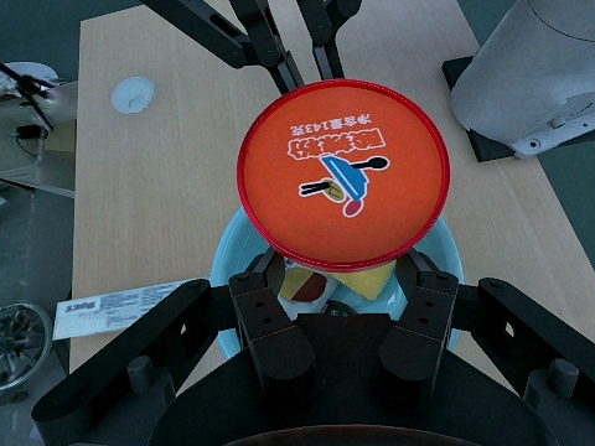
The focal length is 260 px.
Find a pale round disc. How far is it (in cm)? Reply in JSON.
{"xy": [132, 93], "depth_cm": 42.6}
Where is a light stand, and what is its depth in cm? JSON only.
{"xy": [20, 82], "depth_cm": 88.9}
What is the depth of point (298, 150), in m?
0.14
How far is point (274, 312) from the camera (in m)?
0.08
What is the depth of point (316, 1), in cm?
13.1
